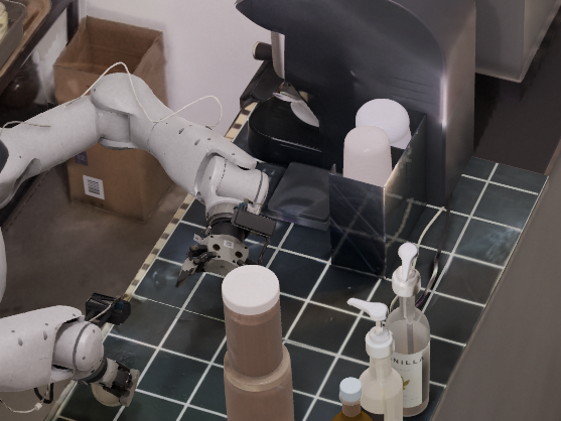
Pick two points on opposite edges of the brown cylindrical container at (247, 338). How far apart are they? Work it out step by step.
Real span ≈ 8.6 cm
Edge pixels: (226, 340), (281, 335)
Apparent span = √((281 - 226)² + (340 - 335)²) = 55 px
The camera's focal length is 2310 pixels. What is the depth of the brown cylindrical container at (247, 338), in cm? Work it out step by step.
Distance = focal length × real span / apparent span = 2310 × 8.6 / 55 = 361.2 cm
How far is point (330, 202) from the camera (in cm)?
402.2
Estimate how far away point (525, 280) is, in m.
4.367
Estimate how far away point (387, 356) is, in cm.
361.5
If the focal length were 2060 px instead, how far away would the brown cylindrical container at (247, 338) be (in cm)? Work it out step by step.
Distance = focal length × real span / apparent span = 2060 × 8.6 / 55 = 322.1 cm
